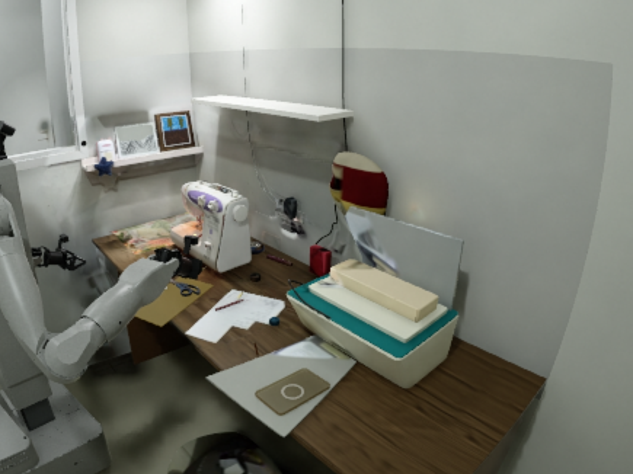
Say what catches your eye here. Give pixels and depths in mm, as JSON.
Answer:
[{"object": "white paper sheet", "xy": [252, 307], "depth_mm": 1464}, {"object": "box", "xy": [386, 288], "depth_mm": 1202}, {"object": "black bag", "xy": [217, 458], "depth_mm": 1514}]

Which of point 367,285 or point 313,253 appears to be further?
point 313,253

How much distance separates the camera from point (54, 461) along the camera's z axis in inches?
51.10

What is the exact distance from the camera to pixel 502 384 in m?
1.12

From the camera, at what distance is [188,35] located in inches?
77.47

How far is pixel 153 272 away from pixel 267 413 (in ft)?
1.59

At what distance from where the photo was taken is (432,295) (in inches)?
45.89

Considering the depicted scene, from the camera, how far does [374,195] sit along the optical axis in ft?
4.47

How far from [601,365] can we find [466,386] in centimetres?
37.2

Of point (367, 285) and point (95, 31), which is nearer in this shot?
point (367, 285)

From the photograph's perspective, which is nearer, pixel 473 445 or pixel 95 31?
pixel 473 445

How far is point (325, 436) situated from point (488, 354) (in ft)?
1.81

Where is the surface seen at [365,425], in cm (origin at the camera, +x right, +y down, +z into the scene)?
(12.8, 43.7, 100.9)

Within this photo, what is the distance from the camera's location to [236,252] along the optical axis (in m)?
1.67

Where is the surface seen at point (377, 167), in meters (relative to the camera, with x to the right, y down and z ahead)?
(0.183, -0.200, 1.342)

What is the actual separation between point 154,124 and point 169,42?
39.8 centimetres

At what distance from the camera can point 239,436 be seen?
5.333ft

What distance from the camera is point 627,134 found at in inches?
33.49
